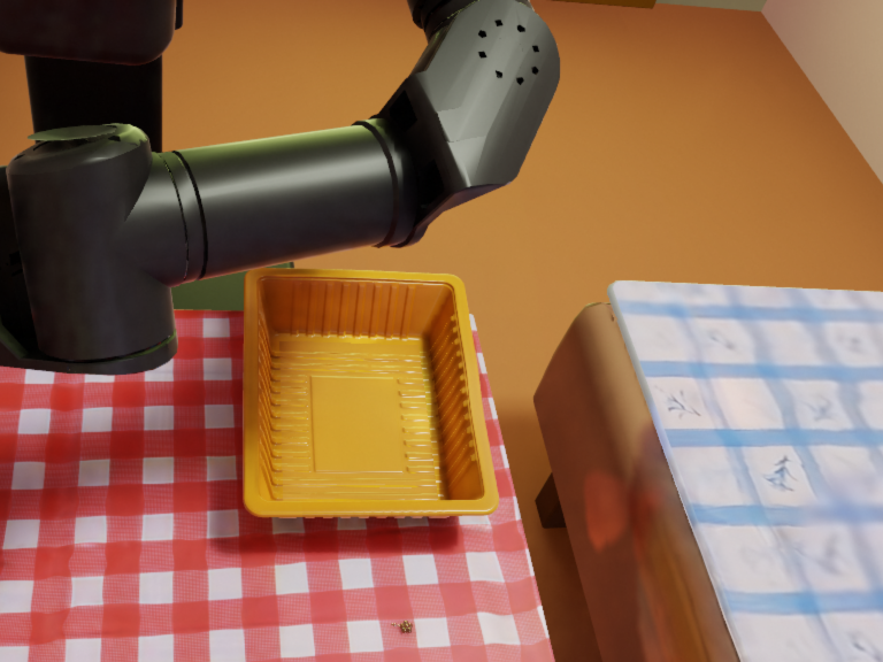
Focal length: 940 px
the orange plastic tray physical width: 8.0 inches
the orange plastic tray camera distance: 33.8 inches
